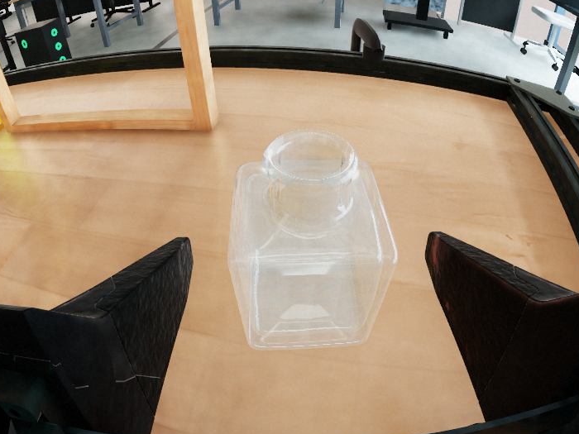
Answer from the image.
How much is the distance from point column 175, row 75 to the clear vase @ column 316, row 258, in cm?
32.7cm

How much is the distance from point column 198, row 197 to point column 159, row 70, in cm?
23.6cm

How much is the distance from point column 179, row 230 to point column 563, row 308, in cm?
18.6cm

